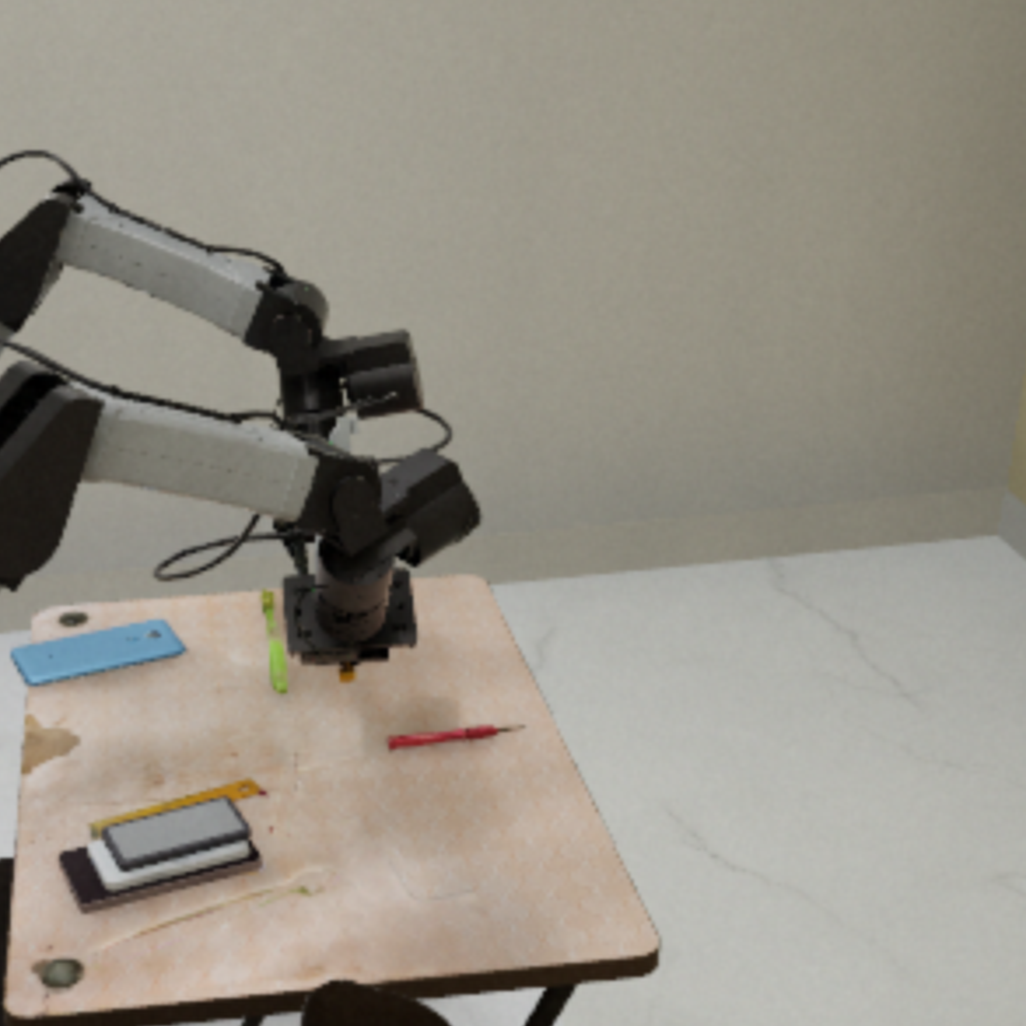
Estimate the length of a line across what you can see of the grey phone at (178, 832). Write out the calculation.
Real size ~ 10.6 cm
Edges: (108, 850), (244, 816)
Size in the image = sqrt((244 - 108)**2 + (850 - 816)**2) = 140 px
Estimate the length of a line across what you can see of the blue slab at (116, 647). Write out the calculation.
Real size ~ 15.0 cm
Edges: (18, 667), (177, 636)
Size in the image = sqrt((177 - 18)**2 + (667 - 636)**2) = 162 px
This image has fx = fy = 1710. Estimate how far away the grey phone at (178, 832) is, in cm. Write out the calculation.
Depth = focal length * real size / size in the image = 1710 * 10.6 / 140 = 129.5 cm
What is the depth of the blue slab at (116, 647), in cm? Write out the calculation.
Depth = focal length * real size / size in the image = 1710 * 15.0 / 162 = 158.3 cm
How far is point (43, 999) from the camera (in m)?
1.153
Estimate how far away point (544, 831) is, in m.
1.329
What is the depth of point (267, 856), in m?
1.303
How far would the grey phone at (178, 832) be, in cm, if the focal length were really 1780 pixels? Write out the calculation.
Depth = focal length * real size / size in the image = 1780 * 10.6 / 140 = 134.8 cm
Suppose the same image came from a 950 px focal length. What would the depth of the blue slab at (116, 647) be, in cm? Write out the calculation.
Depth = focal length * real size / size in the image = 950 * 15.0 / 162 = 88.0 cm
